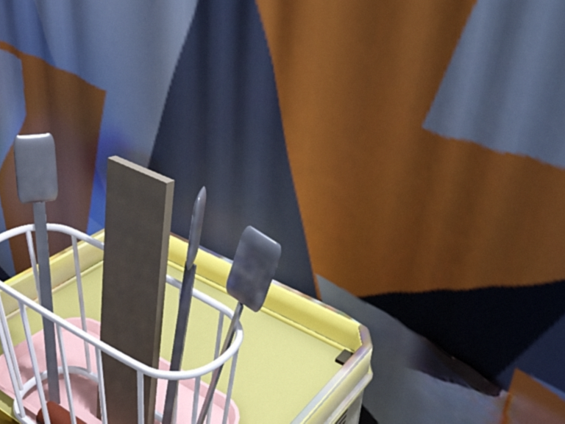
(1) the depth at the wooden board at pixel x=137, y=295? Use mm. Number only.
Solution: 487
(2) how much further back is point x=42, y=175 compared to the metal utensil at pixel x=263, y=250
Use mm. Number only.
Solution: 103
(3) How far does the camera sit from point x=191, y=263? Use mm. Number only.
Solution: 447
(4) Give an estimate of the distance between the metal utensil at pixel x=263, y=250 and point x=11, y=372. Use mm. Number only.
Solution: 230
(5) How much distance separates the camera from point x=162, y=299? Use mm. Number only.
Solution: 481
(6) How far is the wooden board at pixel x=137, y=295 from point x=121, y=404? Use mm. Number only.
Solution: 99
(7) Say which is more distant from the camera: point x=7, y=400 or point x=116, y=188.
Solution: point x=7, y=400
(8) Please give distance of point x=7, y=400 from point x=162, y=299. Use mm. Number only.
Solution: 187
